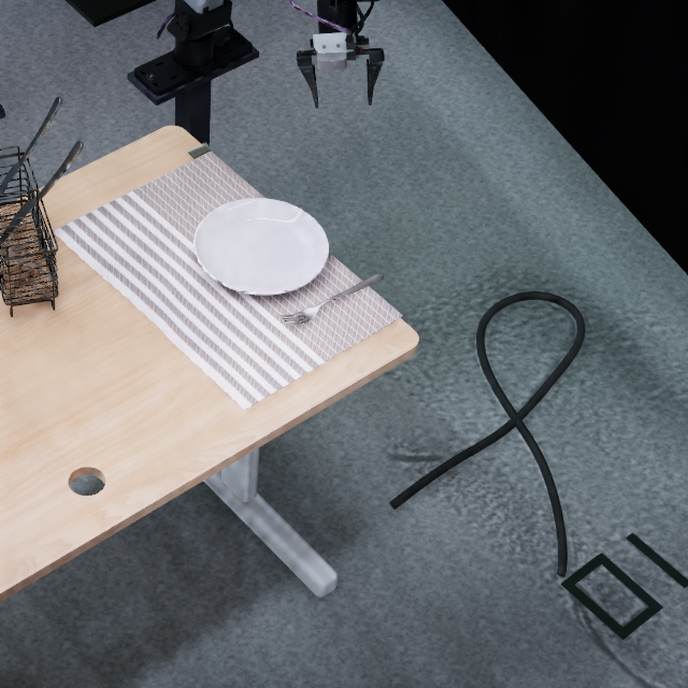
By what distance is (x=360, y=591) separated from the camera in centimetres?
371.4

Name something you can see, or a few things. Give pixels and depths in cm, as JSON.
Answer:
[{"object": "black wire cutlery holder", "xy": [31, 194], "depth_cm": 332.5}, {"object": "table knife", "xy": [62, 168], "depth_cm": 322.3}, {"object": "silver fork", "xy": [313, 313], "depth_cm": 329.6}, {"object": "white round plate", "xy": [290, 246], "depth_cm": 338.6}]

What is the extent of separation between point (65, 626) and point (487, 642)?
687 mm

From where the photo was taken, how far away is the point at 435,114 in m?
4.544

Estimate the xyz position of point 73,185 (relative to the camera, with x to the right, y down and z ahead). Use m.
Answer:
(-0.417, -0.244, 3.457)

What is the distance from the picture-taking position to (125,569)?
3717 mm

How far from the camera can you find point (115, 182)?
3468 mm

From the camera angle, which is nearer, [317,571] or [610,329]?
[317,571]

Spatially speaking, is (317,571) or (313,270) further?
(317,571)

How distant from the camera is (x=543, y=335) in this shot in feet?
13.577

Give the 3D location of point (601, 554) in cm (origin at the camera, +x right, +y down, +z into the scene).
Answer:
(43.6, 35.6, 379.7)

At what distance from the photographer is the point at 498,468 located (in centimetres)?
391.4

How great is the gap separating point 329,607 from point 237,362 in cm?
63.0

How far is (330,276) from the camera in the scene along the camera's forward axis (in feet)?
11.008

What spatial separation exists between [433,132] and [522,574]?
3.639ft

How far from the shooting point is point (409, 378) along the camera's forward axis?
404.5cm

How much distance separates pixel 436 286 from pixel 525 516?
56.2 centimetres

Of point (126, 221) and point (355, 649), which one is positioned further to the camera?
point (355, 649)
